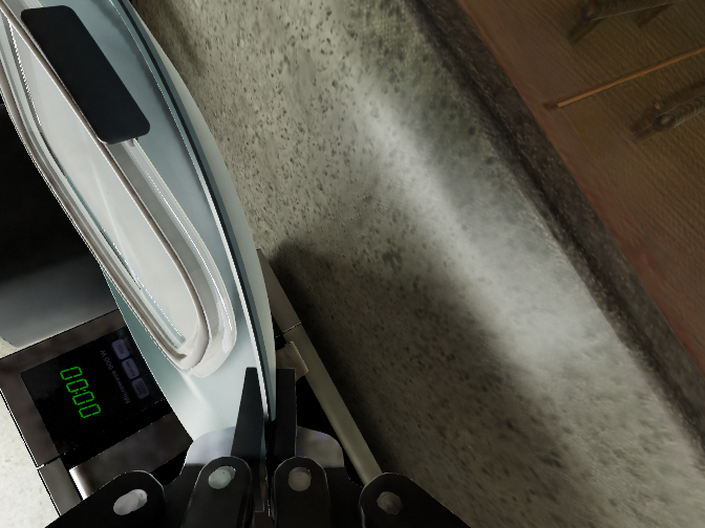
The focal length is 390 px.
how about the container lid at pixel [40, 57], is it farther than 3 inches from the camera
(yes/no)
Yes.

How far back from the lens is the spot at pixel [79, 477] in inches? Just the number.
9.1

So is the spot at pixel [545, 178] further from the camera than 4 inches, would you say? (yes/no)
Yes.

